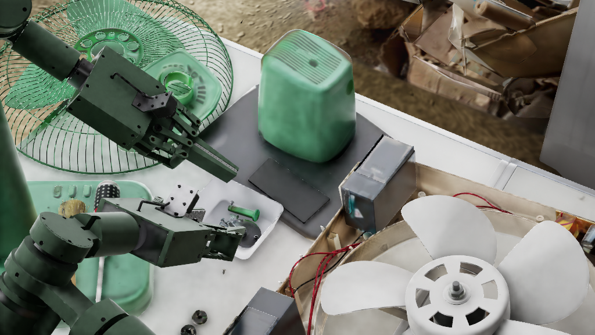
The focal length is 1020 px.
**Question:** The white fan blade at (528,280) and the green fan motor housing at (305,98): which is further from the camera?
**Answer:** The green fan motor housing is deeper.

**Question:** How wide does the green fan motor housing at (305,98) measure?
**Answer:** I'd estimate 0.13 m.

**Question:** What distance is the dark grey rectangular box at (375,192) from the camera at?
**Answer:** Depth: 1.22 m.

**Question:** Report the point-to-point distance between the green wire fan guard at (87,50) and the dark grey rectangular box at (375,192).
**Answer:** It's about 0.51 m.

